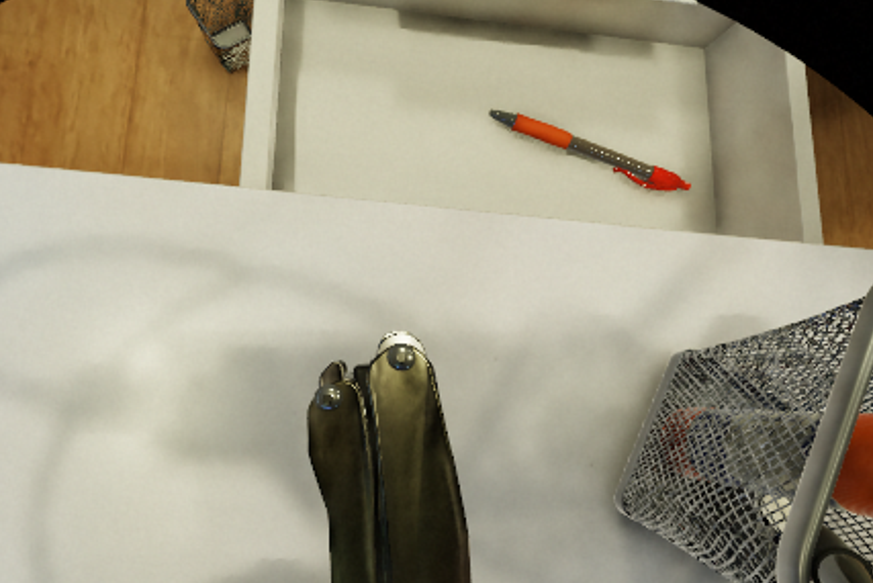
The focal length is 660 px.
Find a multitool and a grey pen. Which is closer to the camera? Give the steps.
Multitool: at (422, 524), depth ≈ 15.2 cm
Grey pen: at (612, 158), depth ≈ 42.7 cm
Depths: 15.2 < 42.7
Closer to the camera: multitool
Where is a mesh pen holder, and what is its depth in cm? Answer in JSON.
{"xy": [232, 39], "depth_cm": 103.0}
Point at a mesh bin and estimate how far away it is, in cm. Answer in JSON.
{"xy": [839, 420], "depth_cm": 15.0}
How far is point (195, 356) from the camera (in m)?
0.232
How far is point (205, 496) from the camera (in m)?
0.224
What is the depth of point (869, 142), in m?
1.218
